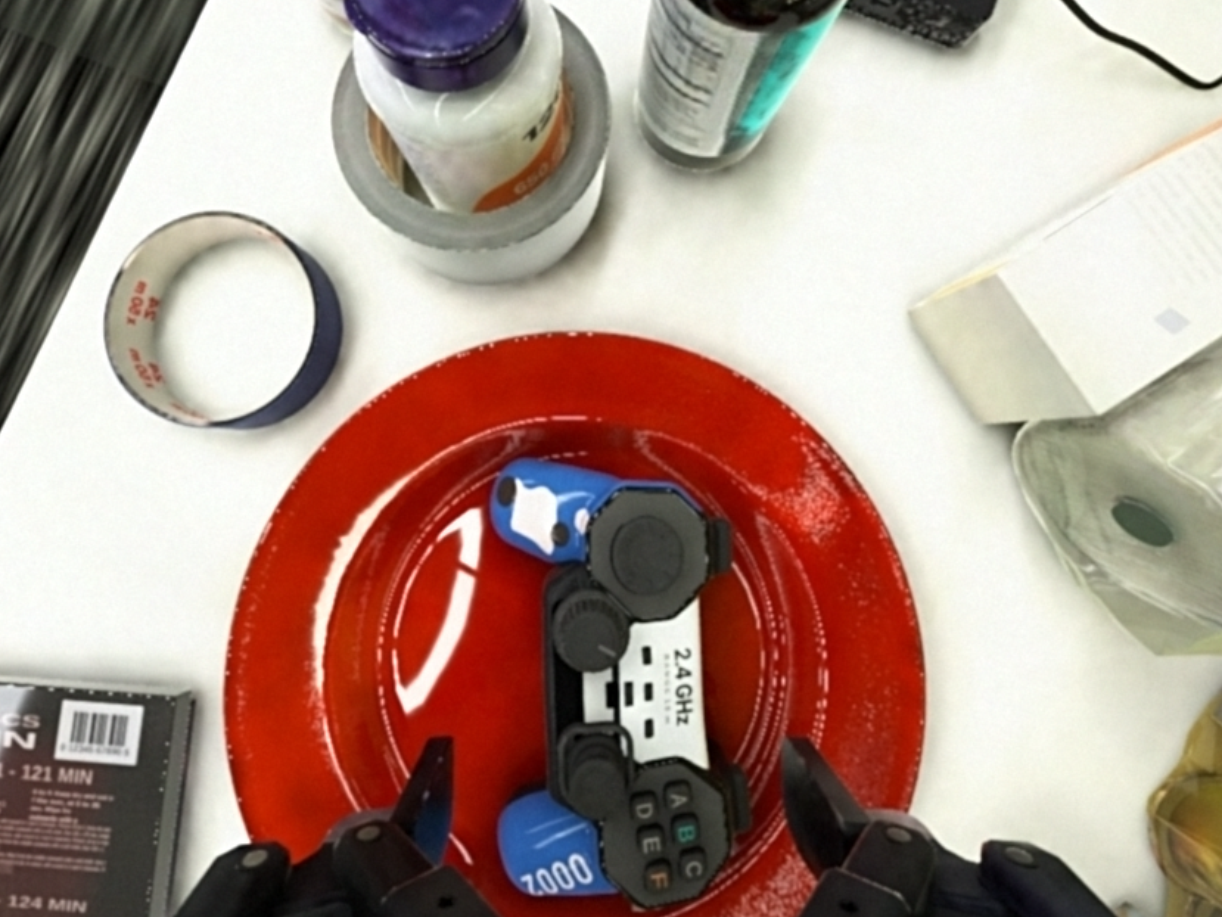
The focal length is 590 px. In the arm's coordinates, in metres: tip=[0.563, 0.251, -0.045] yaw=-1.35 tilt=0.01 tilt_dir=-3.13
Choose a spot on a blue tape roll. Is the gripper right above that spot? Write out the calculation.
Blue tape roll: pixel (146, 270)
Going straight down, the gripper lands at: (610, 700)
Offset right in the image ≈ -0.187 m
Offset up in the image ≈ 0.158 m
Image right, in the arm's axes = (cos(yaw), sin(yaw)) = (cos(-1.35), sin(-1.35)) = (0.219, -0.976)
Image up, in the arm's axes = (-sin(yaw), cos(yaw)) = (0.976, 0.219)
Move = offset right * image right + offset up * image up = -0.187 * (0.219, -0.976) + 0.158 * (0.976, 0.219) = (0.113, 0.217) m
New position = tip + move = (0.563, 0.251) + (0.113, 0.217) = (0.676, 0.468) m
Distance to move = sqrt(0.113^2 + 0.217^2) = 0.245 m
Lined up (within 0.02 m)? 0.245 >= 0.02, so no
